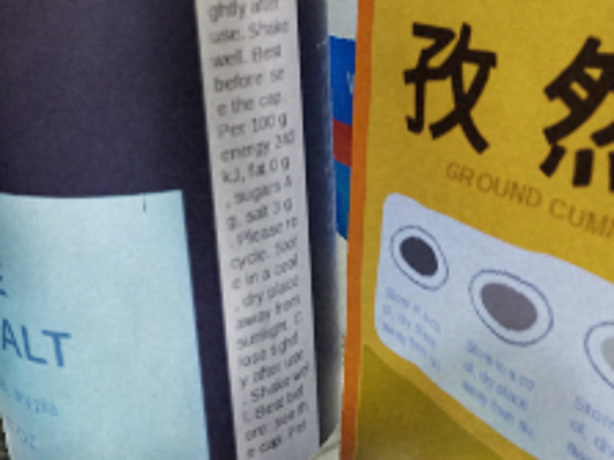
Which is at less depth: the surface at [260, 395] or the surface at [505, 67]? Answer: the surface at [505, 67]
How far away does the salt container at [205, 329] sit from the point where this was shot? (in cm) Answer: 17.3cm
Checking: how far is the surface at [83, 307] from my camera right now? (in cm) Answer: 16.9cm
